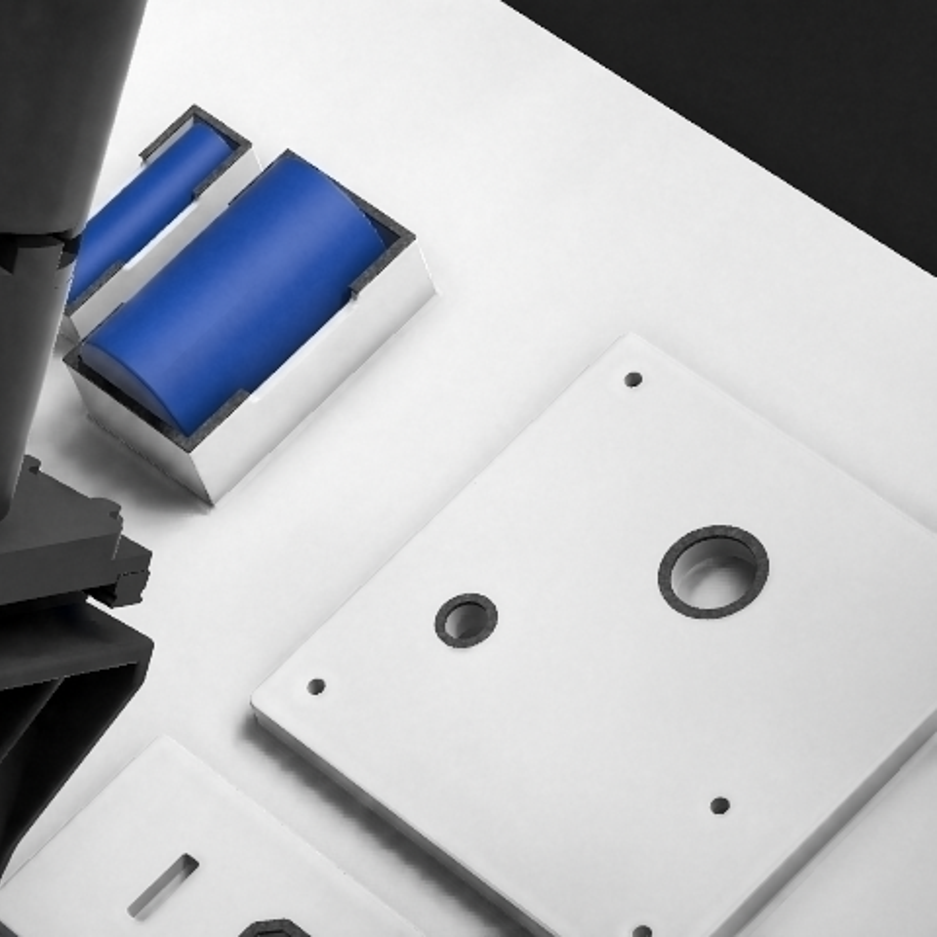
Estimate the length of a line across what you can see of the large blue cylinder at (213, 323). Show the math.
Actual size ~ 6.0 cm
Opposite edges: (134, 398), (349, 198)
Size in the image = sqrt((349 - 134)**2 + (398 - 198)**2) = 294 px
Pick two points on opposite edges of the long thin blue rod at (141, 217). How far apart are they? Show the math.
Actual size ~ 1.2 cm
Opposite edges: (118, 193), (158, 235)
Size in the image = sqrt((158 - 118)**2 + (235 - 193)**2) = 58 px
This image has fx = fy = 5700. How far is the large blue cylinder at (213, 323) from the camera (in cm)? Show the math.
Distance = focal length * actual size / size in the image = 5700 * 6.0 / 294 = 116.3 cm
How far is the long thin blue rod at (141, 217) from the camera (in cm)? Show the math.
Distance = focal length * actual size / size in the image = 5700 * 1.2 / 58 = 117.9 cm
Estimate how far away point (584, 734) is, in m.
1.089
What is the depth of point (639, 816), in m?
1.075
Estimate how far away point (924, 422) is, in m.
1.119
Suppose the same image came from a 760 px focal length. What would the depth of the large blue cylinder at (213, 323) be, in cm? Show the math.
Distance = focal length * actual size / size in the image = 760 * 6.0 / 294 = 15.5 cm
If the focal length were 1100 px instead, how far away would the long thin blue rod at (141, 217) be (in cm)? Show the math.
Distance = focal length * actual size / size in the image = 1100 * 1.2 / 58 = 22.8 cm
